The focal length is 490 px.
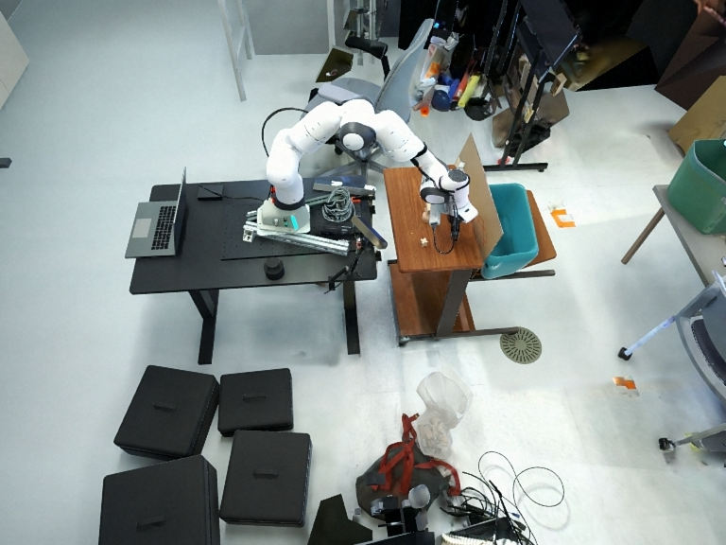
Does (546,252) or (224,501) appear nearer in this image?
(224,501)

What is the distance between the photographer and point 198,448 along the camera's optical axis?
2.205 meters

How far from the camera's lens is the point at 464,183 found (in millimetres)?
1758

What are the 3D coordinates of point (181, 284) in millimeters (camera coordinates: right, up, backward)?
(-731, -48, -1966)

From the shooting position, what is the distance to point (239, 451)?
2.109 m

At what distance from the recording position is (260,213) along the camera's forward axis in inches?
82.10

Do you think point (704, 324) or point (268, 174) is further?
point (704, 324)

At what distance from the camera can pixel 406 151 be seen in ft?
5.453

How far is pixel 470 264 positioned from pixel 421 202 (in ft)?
1.271

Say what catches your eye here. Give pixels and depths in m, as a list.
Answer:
- grey chair (706,341): 2.112 m
- laptop (164,219): 2.136 m
- cardboard backdrop (487,236): 1.999 m

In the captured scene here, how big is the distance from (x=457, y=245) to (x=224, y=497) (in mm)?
1417

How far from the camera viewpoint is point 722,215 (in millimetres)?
2186

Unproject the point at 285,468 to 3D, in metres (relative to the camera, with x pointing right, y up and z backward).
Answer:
(-0.332, -0.834, -2.071)

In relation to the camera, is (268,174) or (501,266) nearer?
(268,174)

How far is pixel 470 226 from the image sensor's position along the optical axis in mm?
2101

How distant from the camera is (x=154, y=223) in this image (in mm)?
2125

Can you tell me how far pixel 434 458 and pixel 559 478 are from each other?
1.864 feet

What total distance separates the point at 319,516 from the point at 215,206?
1.420 m
